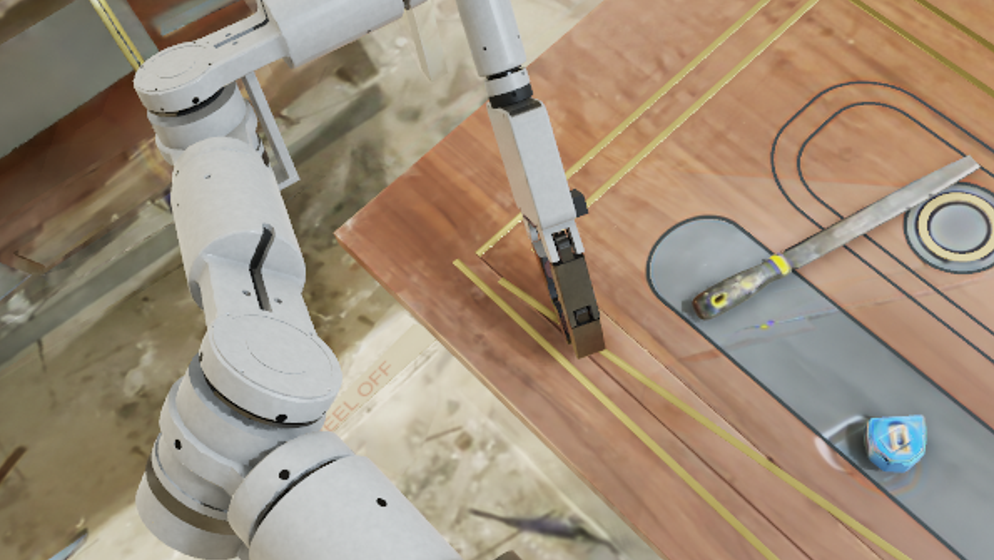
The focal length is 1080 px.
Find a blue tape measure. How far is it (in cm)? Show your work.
Pixel: (896, 437)
Opposite edges: (894, 416), (897, 471)
Span in pixels = √((897 - 894)² + (471 - 416)²) = 55 px
True span ≈ 6.0 cm
Distance = focal length × true span / span in pixels = 1080 × 6.0 / 55 = 117.8 cm
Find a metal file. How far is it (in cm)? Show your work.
Pixel: (817, 248)
Opposite edges: (695, 311), (978, 164)
Span in pixels = √((978 - 695)² + (311 - 164)²) = 319 px
True span ≈ 39.2 cm
Distance = focal length × true span / span in pixels = 1080 × 39.2 / 319 = 132.7 cm
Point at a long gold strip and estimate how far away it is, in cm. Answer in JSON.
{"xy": [590, 388], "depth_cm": 126.7}
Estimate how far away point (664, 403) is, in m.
1.250
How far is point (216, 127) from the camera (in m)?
0.991
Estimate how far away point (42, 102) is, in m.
2.332
